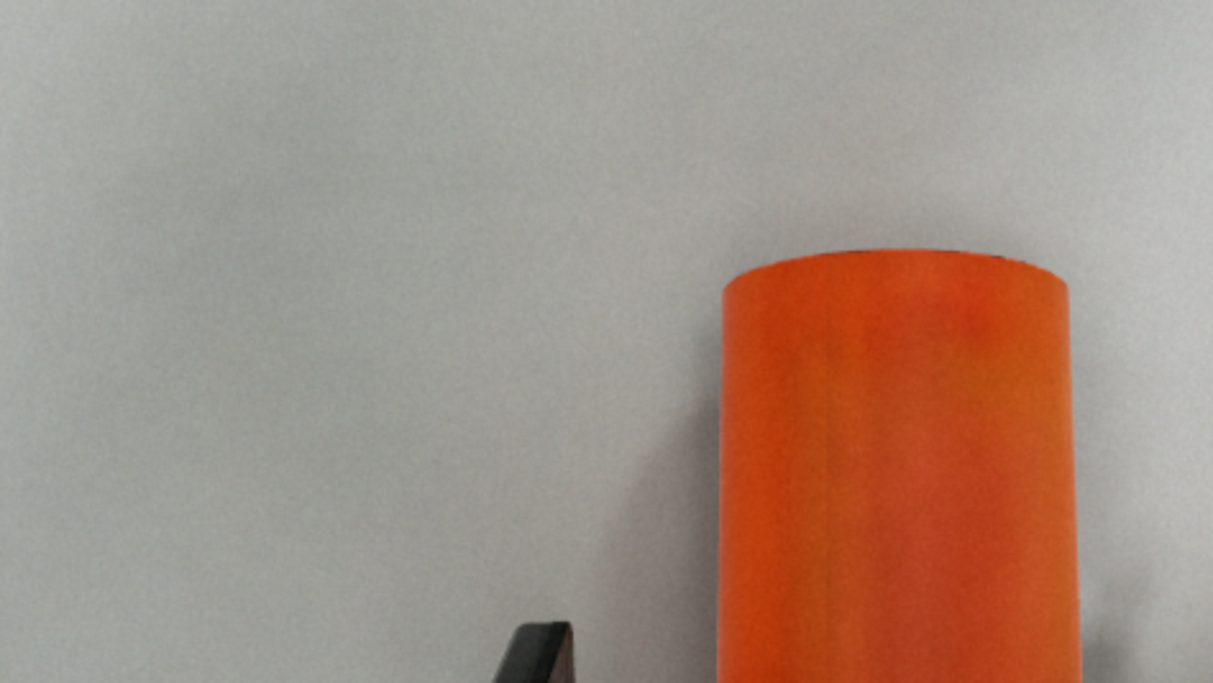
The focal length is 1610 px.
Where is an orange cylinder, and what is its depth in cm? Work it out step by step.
Pixel: (891, 574)
Edge pixels: (719, 596), (1079, 596)
Apparent size = 1079 - 719 = 360 px
Actual size ≈ 4.3 cm
Depth = focal length × actual size / apparent size = 1610 × 4.3 / 360 = 19.2 cm
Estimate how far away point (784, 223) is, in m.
0.24
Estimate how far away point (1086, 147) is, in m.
0.24
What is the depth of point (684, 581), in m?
0.23
